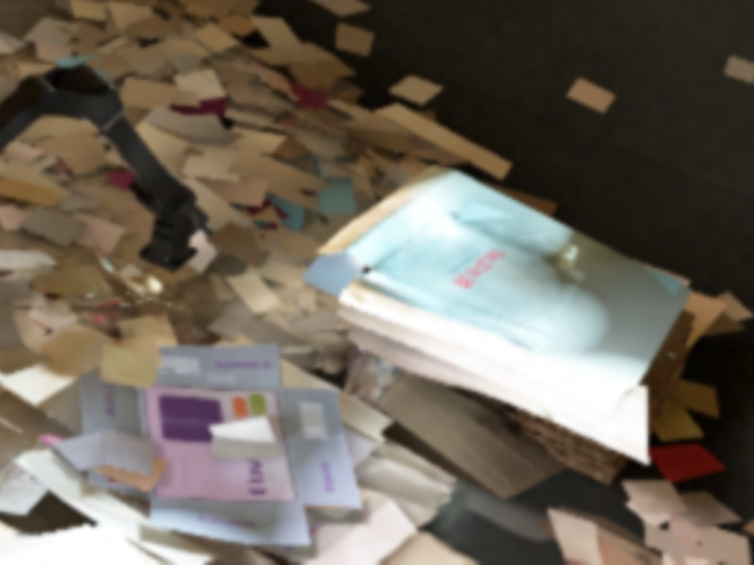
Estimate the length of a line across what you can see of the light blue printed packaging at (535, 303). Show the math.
Physical size ≈ 47.8 cm
Opposite edges: (362, 217), (650, 361)
Apparent size = √((650 - 362)² + (361 - 217)²) = 322 px
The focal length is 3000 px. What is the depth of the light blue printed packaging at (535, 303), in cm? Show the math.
Depth = focal length · physical size / apparent size = 3000 · 47.8 / 322 = 445.3 cm
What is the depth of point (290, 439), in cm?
402.8
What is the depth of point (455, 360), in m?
4.072
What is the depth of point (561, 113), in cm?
511.0
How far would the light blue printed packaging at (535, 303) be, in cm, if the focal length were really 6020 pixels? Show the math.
Depth = focal length · physical size / apparent size = 6020 · 47.8 / 322 = 893.7 cm
